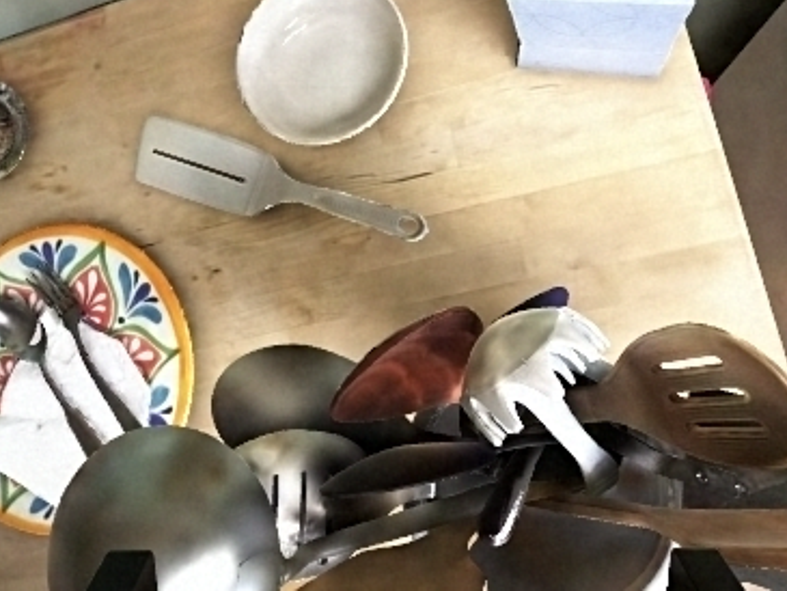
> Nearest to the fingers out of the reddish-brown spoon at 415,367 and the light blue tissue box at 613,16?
The reddish-brown spoon.
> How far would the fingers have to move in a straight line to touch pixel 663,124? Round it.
About 44 centimetres.
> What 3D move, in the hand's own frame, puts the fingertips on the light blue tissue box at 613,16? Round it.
Right by 13 centimetres, up by 11 centimetres, forward by 31 centimetres.
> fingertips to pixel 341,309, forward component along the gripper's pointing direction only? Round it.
About 40 centimetres.
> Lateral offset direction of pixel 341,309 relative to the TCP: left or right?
Left.
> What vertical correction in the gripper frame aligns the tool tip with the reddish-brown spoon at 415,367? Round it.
Down by 3 centimetres.
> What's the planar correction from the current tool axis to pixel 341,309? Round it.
Left by 4 centimetres, down by 12 centimetres.
